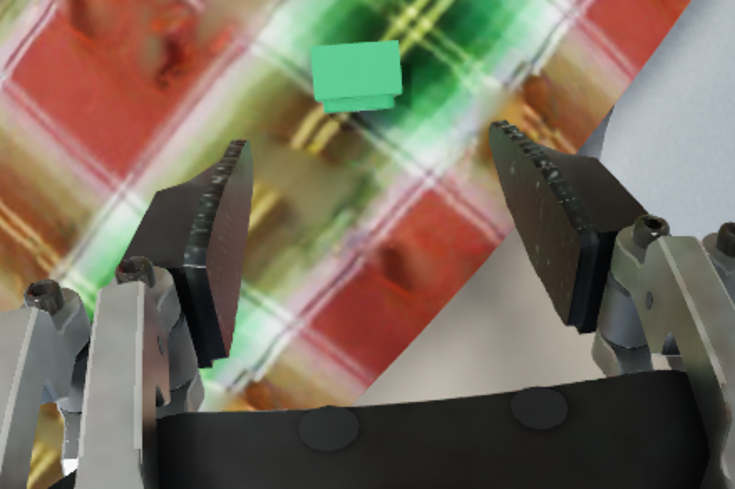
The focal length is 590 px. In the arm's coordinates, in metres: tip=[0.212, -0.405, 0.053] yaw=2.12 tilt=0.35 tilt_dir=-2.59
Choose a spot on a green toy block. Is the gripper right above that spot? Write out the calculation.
Green toy block: at (352, 66)
Going straight down, the gripper lands at: (358, 137)
Gap right in the image ≈ -0.001 m
Gap up in the image ≈ 0.024 m
Image right, in the arm's axes = (cos(yaw), sin(yaw)) = (cos(2.12), sin(2.12)) = (-0.522, 0.853)
Image up, in the arm's axes = (-sin(yaw), cos(yaw)) = (-0.853, -0.522)
Move = gap right × image right + gap up × image up = -0.001 × (-0.522, 0.853) + 0.024 × (-0.853, -0.522) = (-0.020, -0.013) m
New position = tip + move = (0.212, -0.405) + (-0.020, -0.013) = (0.192, -0.418) m
Length of the move = √((-0.020)² + (-0.013)²) = 0.024 m
Lined up (within 0.02 m)? 0.024 ≥ 0.02, so no
